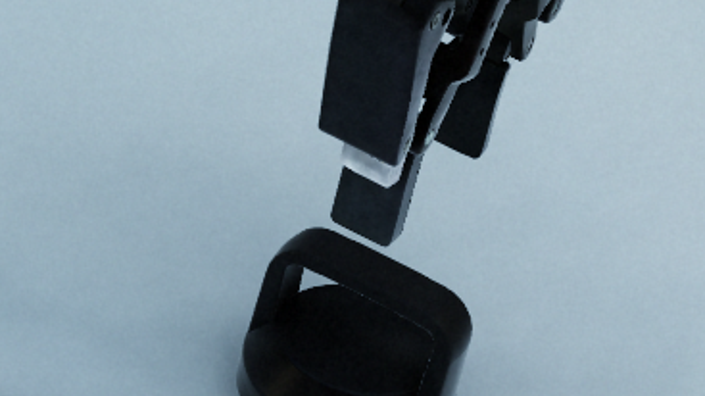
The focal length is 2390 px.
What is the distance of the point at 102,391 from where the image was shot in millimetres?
808

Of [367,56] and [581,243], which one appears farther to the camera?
[581,243]

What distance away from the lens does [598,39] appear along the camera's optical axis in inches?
41.76

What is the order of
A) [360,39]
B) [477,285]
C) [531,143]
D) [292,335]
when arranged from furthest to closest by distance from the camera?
[531,143], [477,285], [292,335], [360,39]

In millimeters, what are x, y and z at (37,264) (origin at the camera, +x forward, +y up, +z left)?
(854, -24, 112)

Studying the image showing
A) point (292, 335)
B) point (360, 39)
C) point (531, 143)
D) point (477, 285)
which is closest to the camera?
point (360, 39)

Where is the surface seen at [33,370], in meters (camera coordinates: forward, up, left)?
(0.809, -0.058, 0.108)

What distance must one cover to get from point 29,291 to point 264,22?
217mm

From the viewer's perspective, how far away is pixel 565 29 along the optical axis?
106.1 centimetres

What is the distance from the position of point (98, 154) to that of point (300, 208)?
8.0cm

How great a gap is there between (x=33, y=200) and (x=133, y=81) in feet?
0.31

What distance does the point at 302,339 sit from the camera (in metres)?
0.81

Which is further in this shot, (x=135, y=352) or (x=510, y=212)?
(x=510, y=212)

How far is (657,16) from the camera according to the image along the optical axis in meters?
1.09

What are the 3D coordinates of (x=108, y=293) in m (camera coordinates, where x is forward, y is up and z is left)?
(0.850, -0.034, 0.087)

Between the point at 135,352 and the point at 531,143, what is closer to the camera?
the point at 135,352

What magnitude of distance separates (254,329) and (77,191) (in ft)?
0.35

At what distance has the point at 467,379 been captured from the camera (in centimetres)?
85.4

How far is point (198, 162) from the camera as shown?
36.36 inches

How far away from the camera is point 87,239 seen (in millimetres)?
871

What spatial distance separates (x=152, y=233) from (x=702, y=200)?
0.24 meters

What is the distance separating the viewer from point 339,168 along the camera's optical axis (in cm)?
94.0

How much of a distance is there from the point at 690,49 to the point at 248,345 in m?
0.34
